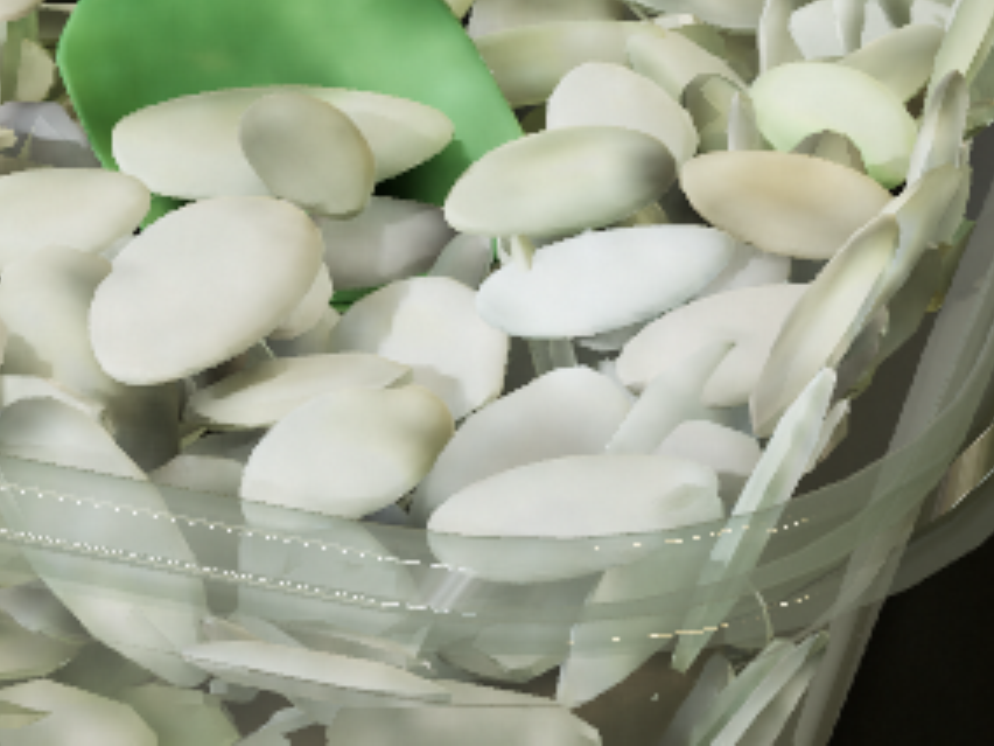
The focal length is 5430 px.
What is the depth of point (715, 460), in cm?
36.2
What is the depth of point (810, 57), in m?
0.44
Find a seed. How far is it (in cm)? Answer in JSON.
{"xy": [355, 467], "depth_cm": 35.9}
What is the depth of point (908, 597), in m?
0.44
